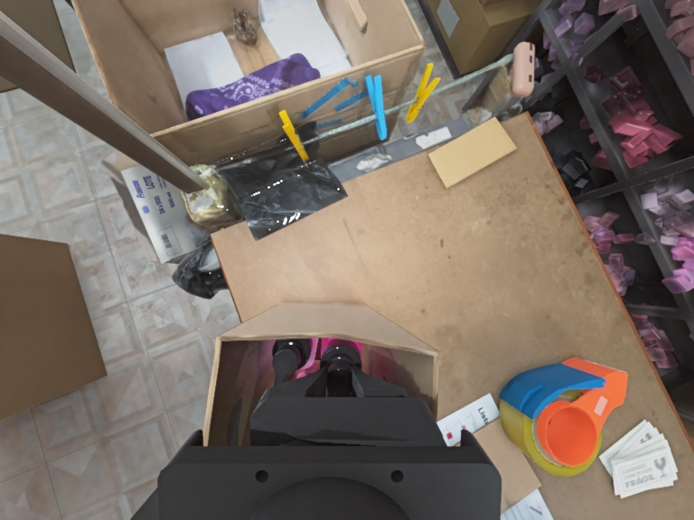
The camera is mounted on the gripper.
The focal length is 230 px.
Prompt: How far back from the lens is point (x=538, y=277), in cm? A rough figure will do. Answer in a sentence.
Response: The estimated depth of point (x=538, y=277) from the camera is 38 centimetres.

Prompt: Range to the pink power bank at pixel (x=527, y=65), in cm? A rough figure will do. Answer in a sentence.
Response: From where the picture was taken, the pink power bank at pixel (x=527, y=65) is about 36 centimetres away.

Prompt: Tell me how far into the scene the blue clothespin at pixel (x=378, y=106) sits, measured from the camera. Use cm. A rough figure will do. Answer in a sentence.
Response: The camera is separated from the blue clothespin at pixel (x=378, y=106) by 34 centimetres.

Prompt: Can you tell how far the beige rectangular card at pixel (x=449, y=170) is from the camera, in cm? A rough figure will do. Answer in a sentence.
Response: The camera sees the beige rectangular card at pixel (x=449, y=170) at a depth of 38 centimetres.

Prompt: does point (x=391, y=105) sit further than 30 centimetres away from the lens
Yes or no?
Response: yes

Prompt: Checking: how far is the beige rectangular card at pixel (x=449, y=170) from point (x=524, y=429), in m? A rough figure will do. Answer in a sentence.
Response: A string stretched from the beige rectangular card at pixel (x=449, y=170) to point (x=524, y=429) would measure 0.39 metres.

